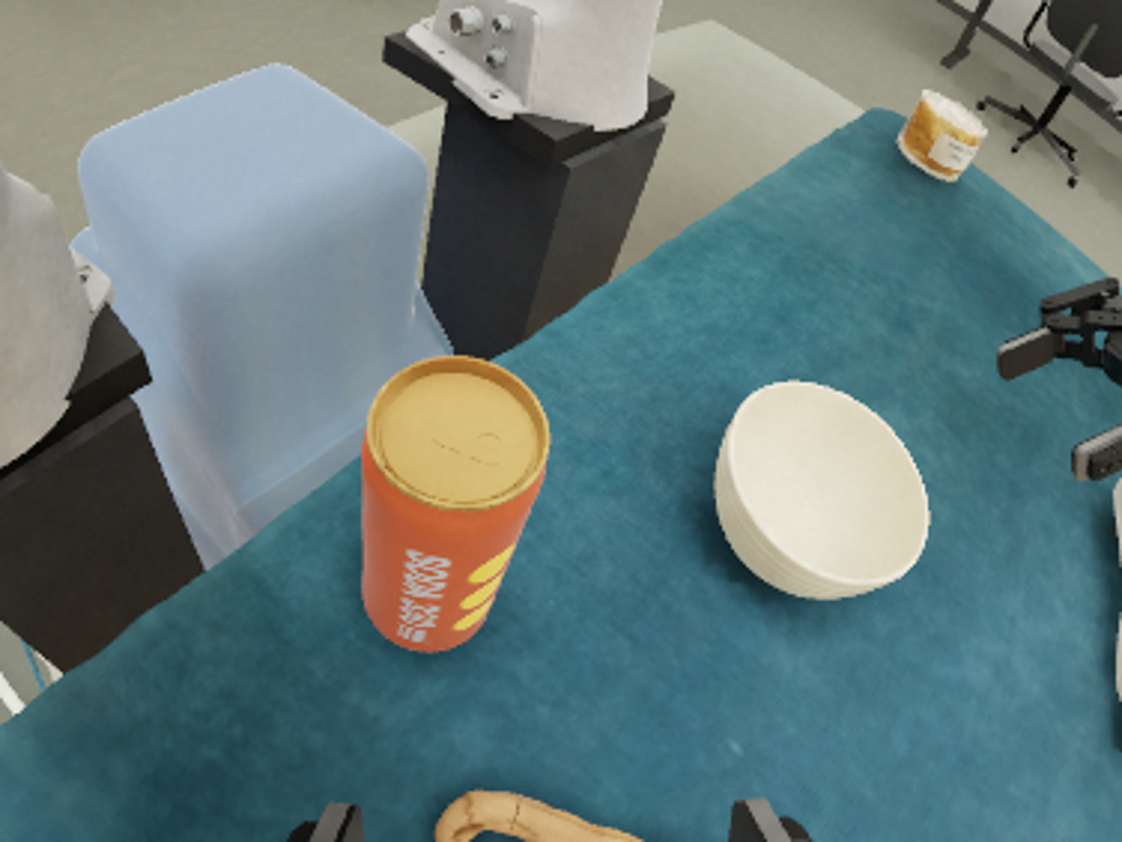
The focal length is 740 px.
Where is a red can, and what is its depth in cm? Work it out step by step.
Pixel: (472, 431)
Edges: (364, 503), (534, 503)
Apparent span = 534 − 364 = 170 px
Real span ≈ 5.3 cm
Distance from the camera = focal length × real span ÷ apparent span = 740 × 5.3 ÷ 170 = 23.1 cm
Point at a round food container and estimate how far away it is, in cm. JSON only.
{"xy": [941, 153], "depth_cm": 67.5}
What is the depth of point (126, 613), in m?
0.469
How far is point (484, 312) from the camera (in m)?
0.727
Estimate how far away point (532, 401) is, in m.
0.233
